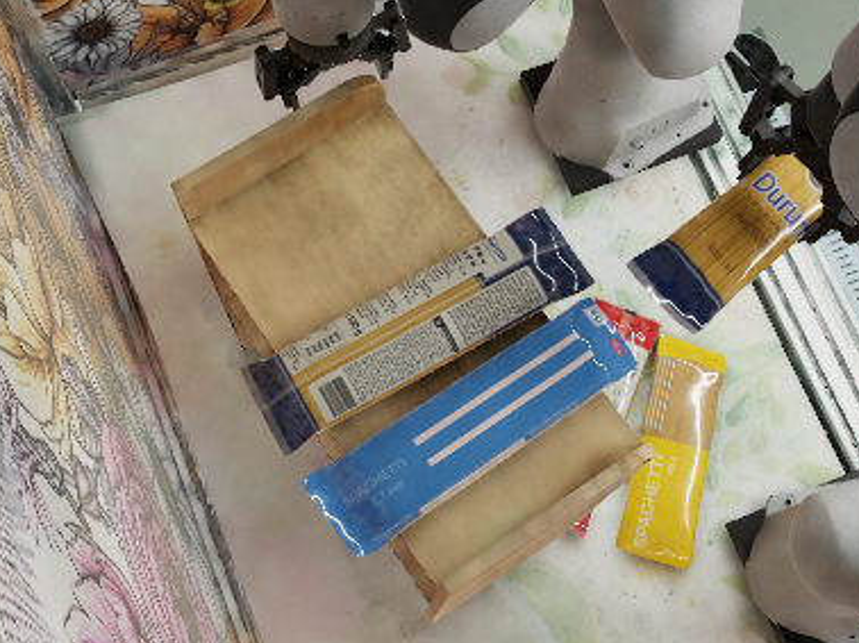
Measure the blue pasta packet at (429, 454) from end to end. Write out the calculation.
Real size ≈ 28.0 cm
Edge pixels: (328, 522), (617, 329)
Apparent size = sqrt((617 - 328)^2 + (522 - 329)^2) = 348 px
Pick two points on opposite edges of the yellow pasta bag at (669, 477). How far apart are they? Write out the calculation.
Real size ≈ 26.1 cm
Edge pixels: (652, 558), (698, 347)
Apparent size = sqrt((698 - 652)^2 + (558 - 347)^2) = 216 px
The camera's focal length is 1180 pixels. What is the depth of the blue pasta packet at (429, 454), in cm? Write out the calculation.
Distance = focal length * real size / apparent size = 1180 * 28.0 / 348 = 94.9 cm
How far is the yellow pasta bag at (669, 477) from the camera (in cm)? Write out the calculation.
Distance = focal length * real size / apparent size = 1180 * 26.1 / 216 = 142.6 cm
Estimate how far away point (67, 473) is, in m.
0.783
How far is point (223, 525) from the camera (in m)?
1.356
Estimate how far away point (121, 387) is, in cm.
118.1
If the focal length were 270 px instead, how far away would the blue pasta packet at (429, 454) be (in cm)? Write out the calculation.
Distance = focal length * real size / apparent size = 270 * 28.0 / 348 = 21.7 cm
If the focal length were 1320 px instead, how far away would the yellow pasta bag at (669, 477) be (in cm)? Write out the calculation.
Distance = focal length * real size / apparent size = 1320 * 26.1 / 216 = 159.5 cm
